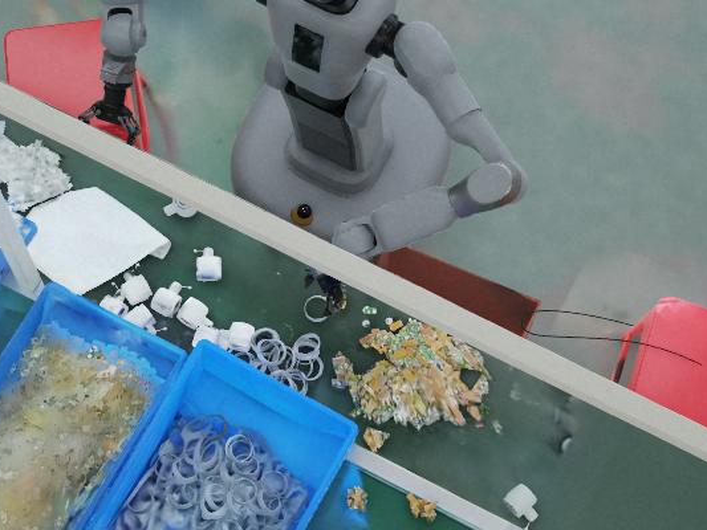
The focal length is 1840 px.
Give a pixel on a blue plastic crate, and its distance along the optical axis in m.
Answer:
[309, 431], 4.228 m

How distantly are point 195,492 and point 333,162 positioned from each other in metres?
1.097

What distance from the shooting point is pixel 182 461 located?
13.706 ft

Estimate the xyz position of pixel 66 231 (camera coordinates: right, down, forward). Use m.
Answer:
(-0.682, -0.081, 4.376)

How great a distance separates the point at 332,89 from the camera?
415.5cm

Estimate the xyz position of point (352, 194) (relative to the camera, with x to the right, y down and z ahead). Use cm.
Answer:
(-0.4, -18.9, 490.8)

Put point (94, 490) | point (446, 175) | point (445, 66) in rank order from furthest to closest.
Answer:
point (446, 175) → point (94, 490) → point (445, 66)

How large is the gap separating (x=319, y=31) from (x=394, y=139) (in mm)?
1081

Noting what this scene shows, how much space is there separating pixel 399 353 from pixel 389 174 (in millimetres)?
812

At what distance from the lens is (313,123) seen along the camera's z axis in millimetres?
4558

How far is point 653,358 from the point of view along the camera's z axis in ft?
15.102

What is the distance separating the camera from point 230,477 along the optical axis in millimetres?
4173

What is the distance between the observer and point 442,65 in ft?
12.740

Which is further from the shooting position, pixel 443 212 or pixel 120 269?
pixel 120 269

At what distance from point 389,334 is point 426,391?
0.169m

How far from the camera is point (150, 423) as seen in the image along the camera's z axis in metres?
4.104

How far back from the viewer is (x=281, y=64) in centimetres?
428.4
